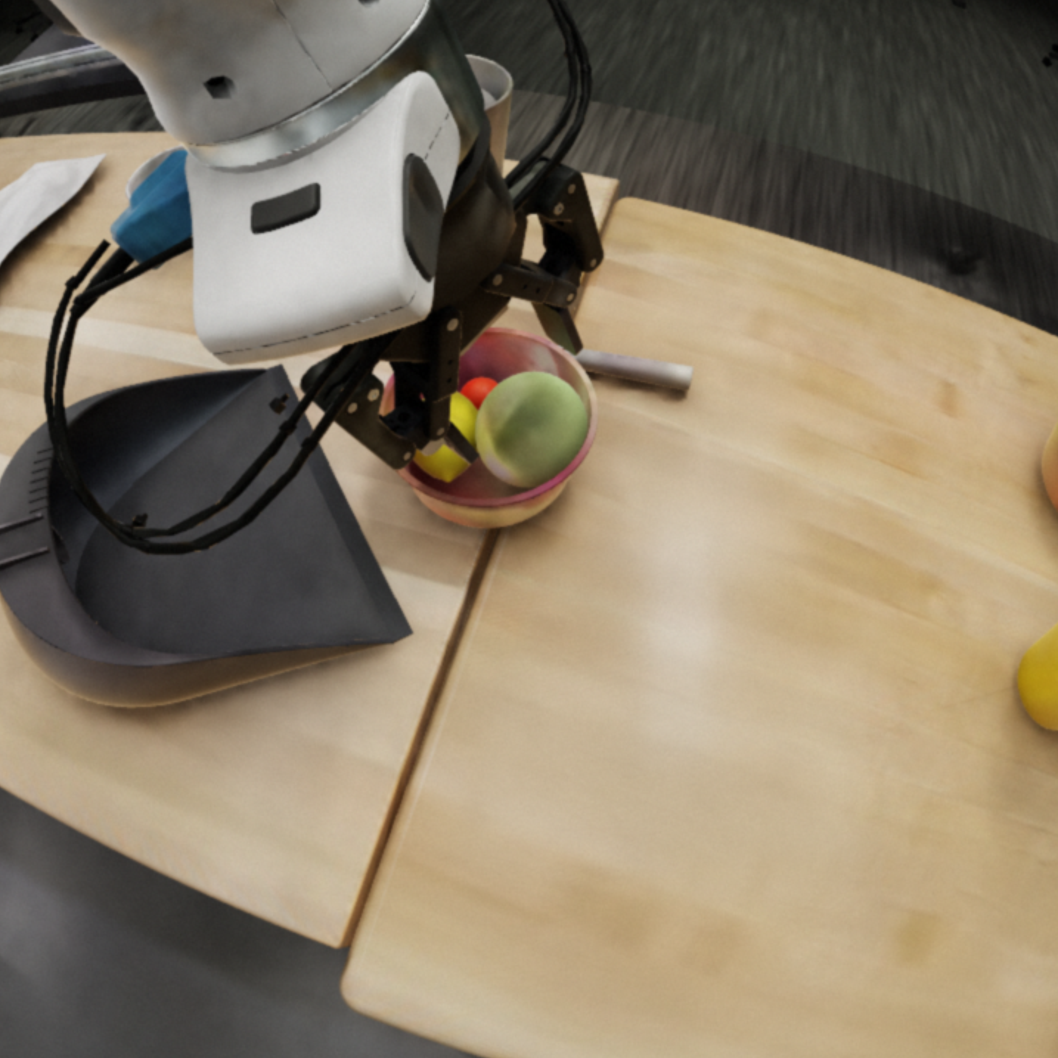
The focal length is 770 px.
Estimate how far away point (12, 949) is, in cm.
119.2
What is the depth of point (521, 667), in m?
0.400
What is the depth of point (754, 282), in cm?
52.1
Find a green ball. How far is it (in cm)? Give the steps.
Pixel: (529, 422)
Endpoints: (488, 469), (570, 386)
Size in pixels = sqrt((570 - 488)^2 + (469 - 386)^2) = 117 px
Physical size: about 6.3 cm
Depth = focal length * physical size / size in pixels = 770 * 6.3 / 117 = 41.5 cm
